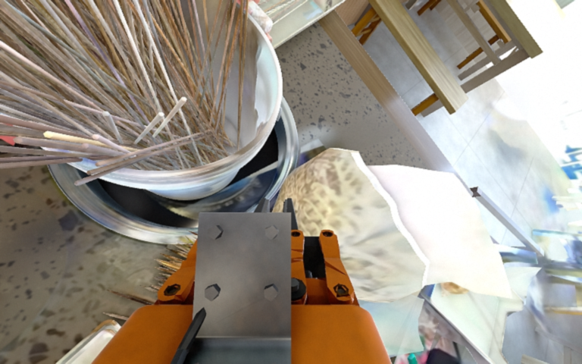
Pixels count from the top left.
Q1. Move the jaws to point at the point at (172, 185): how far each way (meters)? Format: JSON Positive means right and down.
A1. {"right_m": -0.099, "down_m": -0.022}

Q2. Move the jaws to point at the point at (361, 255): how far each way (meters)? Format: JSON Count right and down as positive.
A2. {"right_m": 0.114, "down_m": 0.102}

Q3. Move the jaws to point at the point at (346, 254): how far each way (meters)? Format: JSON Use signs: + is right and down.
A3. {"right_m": 0.089, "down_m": 0.093}

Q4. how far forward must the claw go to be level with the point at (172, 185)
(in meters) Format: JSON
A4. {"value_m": 0.007}

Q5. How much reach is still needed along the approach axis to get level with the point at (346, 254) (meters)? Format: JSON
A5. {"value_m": 0.062}

